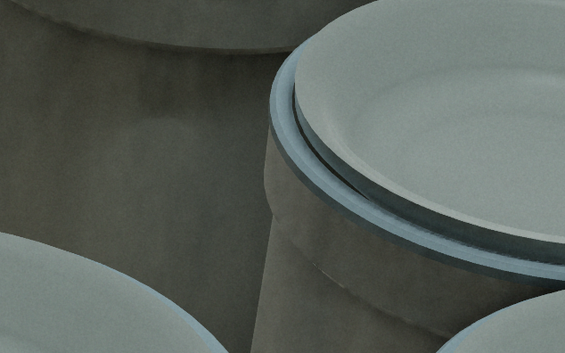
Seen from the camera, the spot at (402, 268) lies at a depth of 64.7 cm.
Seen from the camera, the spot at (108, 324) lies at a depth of 61.1 cm.
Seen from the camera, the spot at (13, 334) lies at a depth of 61.7 cm.
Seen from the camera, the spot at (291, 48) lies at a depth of 73.8 cm.
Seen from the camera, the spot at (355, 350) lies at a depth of 66.6 cm.
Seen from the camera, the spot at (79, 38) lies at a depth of 73.9 cm.
